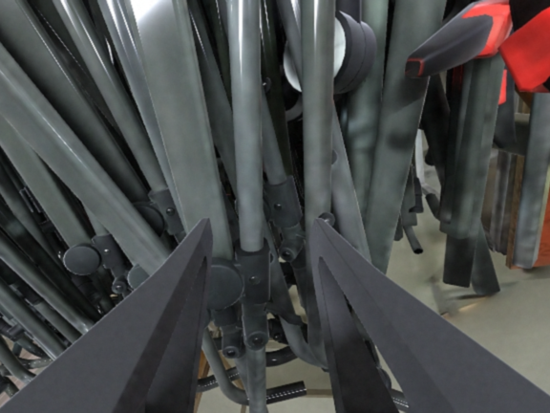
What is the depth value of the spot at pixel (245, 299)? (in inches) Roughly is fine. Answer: 6
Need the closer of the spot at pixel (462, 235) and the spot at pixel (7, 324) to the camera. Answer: spot at pixel (462, 235)
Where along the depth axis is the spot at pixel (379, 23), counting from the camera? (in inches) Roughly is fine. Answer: 7
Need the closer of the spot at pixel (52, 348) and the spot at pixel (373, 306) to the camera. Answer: spot at pixel (373, 306)
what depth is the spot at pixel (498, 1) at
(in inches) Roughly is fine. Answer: 6
